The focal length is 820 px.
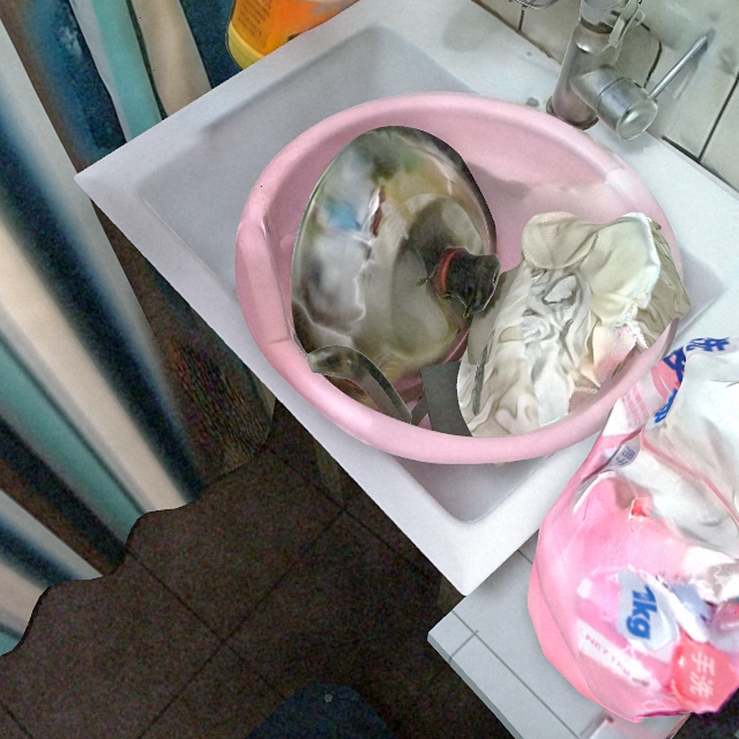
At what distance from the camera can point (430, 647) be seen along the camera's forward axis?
1.339 m

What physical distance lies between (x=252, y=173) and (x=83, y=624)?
2.990 feet

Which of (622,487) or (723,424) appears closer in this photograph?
(723,424)

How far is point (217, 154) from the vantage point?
76.9cm

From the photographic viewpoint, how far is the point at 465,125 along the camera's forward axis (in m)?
0.741

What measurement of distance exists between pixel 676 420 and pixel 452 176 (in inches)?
13.18

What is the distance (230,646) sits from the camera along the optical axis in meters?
1.349

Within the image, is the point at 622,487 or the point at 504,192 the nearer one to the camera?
the point at 622,487

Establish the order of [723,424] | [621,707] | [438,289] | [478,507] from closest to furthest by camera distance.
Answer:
[723,424] → [621,707] → [438,289] → [478,507]

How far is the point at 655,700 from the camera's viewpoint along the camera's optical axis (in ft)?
1.722

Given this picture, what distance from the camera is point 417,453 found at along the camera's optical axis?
0.592 meters

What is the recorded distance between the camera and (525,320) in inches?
25.81

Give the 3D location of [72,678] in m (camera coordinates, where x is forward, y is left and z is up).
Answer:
(1.332, 0.486, -0.505)

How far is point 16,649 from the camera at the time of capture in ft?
4.452

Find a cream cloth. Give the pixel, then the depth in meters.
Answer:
[628, 296], 0.600 meters

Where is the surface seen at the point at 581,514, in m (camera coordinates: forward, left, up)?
(0.549, -0.143, -0.098)

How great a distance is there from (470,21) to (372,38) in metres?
0.099

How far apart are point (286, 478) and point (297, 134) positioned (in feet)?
2.611
